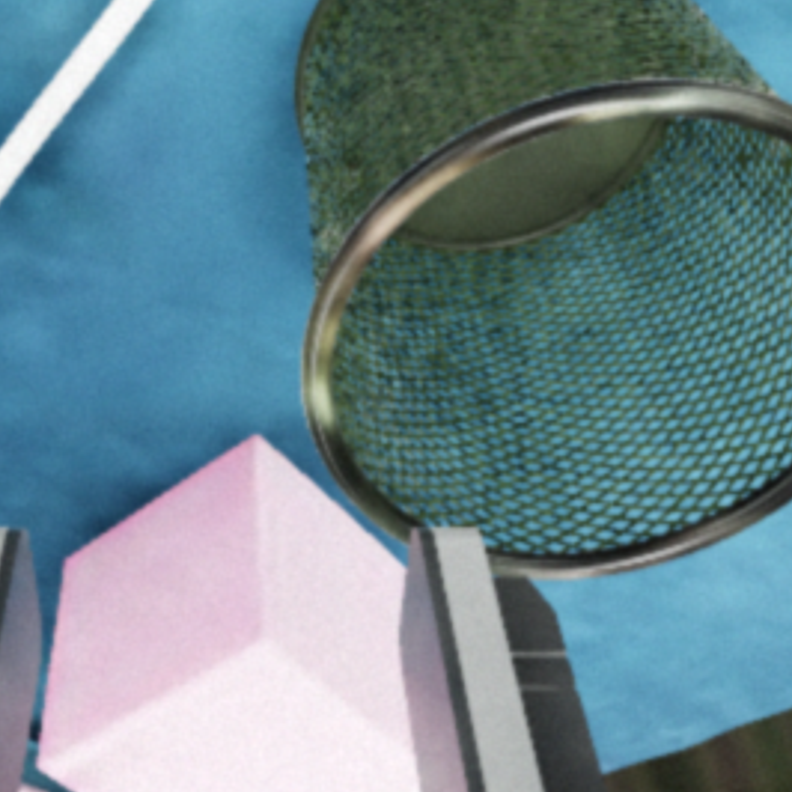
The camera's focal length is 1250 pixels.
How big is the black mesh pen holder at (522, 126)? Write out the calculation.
Actual size ~ 12.4 cm
Opposite edges: (307, 21), (785, 505)
Apparent size = sqrt((785 - 307)**2 + (505 - 21)**2) = 680 px
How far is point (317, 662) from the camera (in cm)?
27.7
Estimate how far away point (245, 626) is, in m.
0.272
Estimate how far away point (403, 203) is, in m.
0.162
